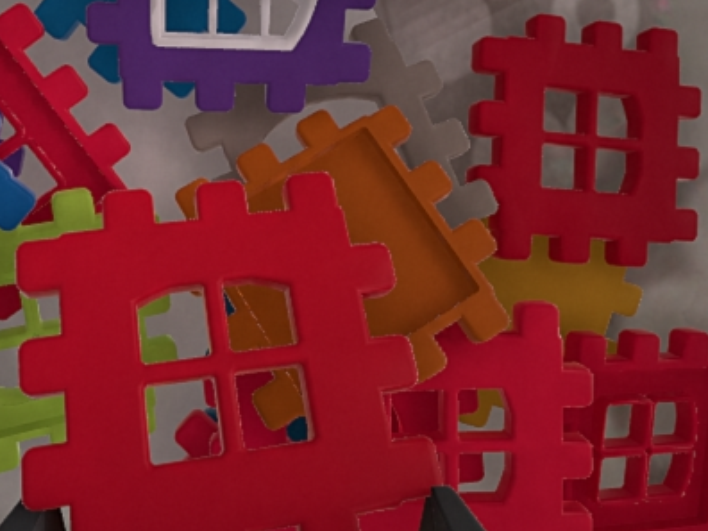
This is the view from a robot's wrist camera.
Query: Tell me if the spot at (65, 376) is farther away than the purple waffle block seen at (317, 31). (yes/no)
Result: no
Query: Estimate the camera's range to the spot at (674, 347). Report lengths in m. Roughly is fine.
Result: Looks like 0.18m.
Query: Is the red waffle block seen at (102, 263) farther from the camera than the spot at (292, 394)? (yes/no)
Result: no
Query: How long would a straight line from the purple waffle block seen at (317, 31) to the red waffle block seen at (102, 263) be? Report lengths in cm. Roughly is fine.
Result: That's roughly 6cm.
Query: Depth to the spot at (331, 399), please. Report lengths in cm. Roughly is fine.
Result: 10cm or so.
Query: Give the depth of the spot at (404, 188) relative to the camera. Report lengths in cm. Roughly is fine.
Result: Roughly 14cm from the viewpoint.
